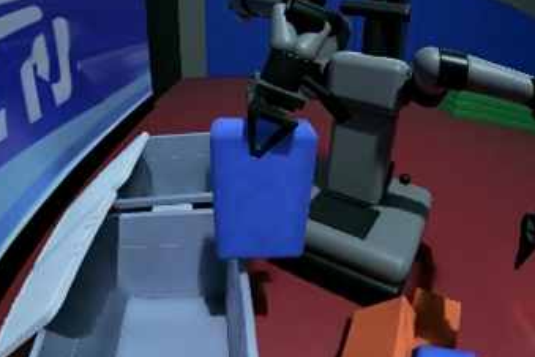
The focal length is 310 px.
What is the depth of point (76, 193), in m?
1.335
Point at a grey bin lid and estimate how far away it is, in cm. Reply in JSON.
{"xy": [18, 337], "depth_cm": 43.3}
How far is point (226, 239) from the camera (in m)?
0.491
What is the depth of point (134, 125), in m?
2.118
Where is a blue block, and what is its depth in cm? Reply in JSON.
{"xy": [250, 221], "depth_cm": 47.5}
